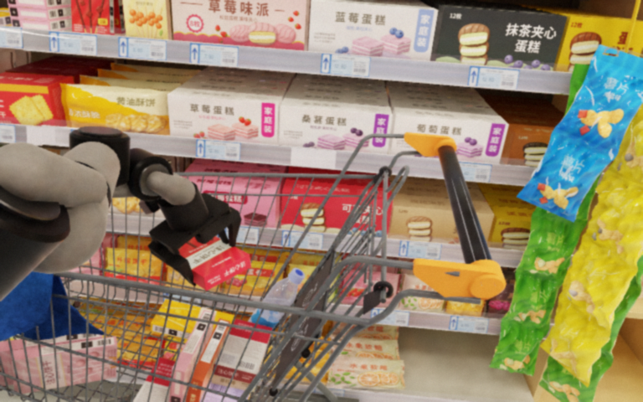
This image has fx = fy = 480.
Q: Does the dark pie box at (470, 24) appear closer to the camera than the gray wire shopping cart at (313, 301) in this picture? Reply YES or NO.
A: NO
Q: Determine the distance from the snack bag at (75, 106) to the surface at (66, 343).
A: 47.8 centimeters
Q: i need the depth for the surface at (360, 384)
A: 122.0 centimeters
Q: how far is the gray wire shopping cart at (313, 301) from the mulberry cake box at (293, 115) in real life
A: 51.9 centimeters
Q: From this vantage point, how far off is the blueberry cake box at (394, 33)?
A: 89.7 centimeters
